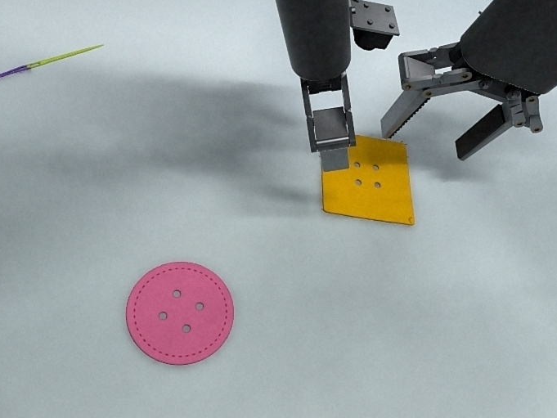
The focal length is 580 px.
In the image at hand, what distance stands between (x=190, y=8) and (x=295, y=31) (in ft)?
1.04

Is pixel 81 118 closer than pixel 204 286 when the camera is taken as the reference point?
No

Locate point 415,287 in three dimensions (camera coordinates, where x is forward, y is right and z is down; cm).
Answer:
(52.4, 12.5, 7.1)

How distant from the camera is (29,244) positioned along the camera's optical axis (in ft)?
1.49

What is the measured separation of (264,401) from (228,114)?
0.27 metres

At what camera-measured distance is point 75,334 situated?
43.4 cm

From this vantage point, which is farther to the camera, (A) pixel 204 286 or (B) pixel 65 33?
(B) pixel 65 33

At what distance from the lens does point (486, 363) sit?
19.92 inches

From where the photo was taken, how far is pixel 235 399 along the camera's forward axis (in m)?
0.44

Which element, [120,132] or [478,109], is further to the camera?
[478,109]

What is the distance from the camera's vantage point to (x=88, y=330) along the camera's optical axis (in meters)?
0.44

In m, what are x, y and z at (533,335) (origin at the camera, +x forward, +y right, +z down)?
(0.532, 0.238, 0.118)

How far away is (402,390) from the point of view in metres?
0.47

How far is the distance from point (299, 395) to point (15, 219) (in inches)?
10.12

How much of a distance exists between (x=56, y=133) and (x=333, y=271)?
265mm

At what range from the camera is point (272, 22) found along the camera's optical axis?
2.083 feet

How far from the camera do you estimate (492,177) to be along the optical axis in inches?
24.12
